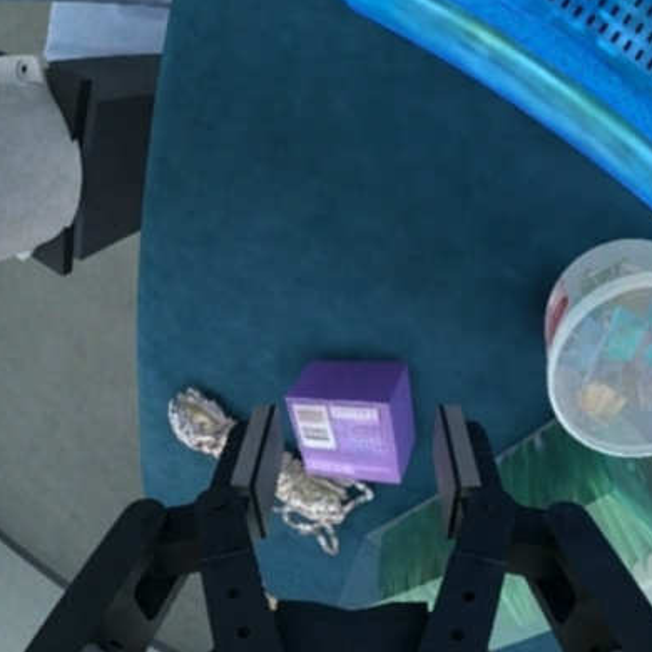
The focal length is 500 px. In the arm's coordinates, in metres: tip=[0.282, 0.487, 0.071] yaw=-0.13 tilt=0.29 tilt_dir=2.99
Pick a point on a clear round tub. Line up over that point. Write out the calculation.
Clear round tub: at (565, 290)
Going straight down, the gripper lands at: (440, 261)
Error right in the picture ≈ 0.071 m
Error up in the picture ≈ 0.003 m
Picture right, in the arm's axes = (cos(yaw), sin(yaw)) = (cos(-0.13), sin(-0.13)) = (0.992, -0.130)
Picture up, in the arm's axes = (-sin(yaw), cos(yaw)) = (0.130, 0.992)
Move = error right · picture right + error up · picture up = 0.071 · (0.992, -0.130) + 0.003 · (0.130, 0.992) = (0.071, -0.006) m
New position = tip + move = (0.282, 0.487) + (0.071, -0.006) = (0.353, 0.481) m
Length of the move = √(0.071² + (-0.006)²) = 0.071 m
Lined up before moving (within 0.02 m)? 0.071 ≥ 0.02, so no
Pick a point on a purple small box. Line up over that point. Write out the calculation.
Purple small box: at (370, 435)
Going straight down, the gripper lands at: (440, 261)
Error right in the picture ≈ -0.027 m
Error up in the picture ≈ -0.098 m
Picture right, in the arm's axes = (cos(yaw), sin(yaw)) = (cos(-0.13), sin(-0.13)) = (0.992, -0.130)
Picture up, in the arm's axes = (-sin(yaw), cos(yaw)) = (0.130, 0.992)
Move = error right · picture right + error up · picture up = -0.027 · (0.992, -0.130) + (-0.098) · (0.130, 0.992) = (-0.040, -0.094) m
New position = tip + move = (0.282, 0.487) + (-0.040, -0.094) = (0.242, 0.393) m
Length of the move = √((-0.040)² + (-0.094)²) = 0.102 m
Lined up before moving (within 0.02 m)? 0.102 ≥ 0.02, so no
